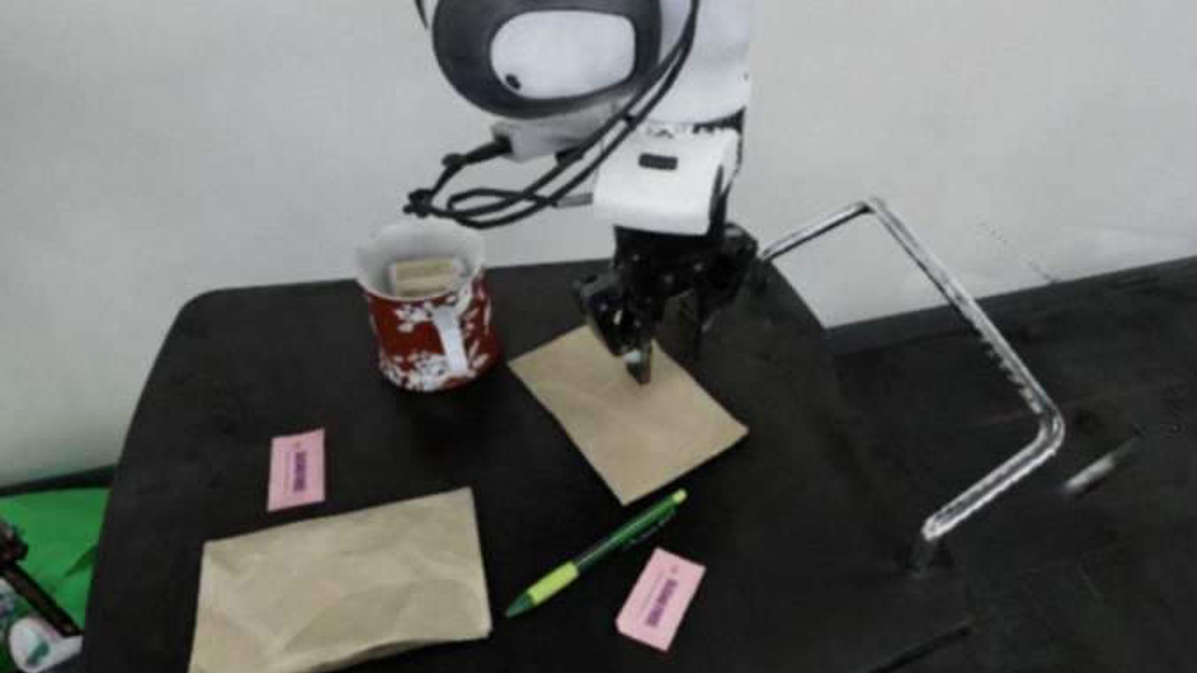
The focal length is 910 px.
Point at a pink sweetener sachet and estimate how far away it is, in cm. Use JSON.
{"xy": [651, 601], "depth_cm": 54.8}
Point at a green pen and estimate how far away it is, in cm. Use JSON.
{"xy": [619, 536], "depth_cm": 57.4}
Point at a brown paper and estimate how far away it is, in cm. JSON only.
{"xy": [640, 426], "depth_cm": 65.1}
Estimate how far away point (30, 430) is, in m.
1.57
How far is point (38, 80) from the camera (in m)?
1.20
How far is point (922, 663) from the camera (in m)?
1.57
